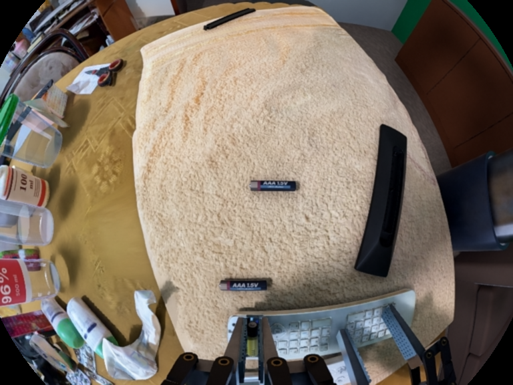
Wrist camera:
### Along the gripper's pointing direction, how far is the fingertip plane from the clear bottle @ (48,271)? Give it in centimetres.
1.1 cm

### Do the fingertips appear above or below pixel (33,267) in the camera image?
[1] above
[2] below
[2]

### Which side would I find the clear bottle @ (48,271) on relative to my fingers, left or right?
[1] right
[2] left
[2]

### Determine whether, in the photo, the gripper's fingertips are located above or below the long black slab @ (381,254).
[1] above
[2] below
[2]

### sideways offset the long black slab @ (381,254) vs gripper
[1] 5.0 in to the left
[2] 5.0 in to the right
[2]

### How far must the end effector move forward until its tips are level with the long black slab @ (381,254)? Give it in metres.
0.015 m

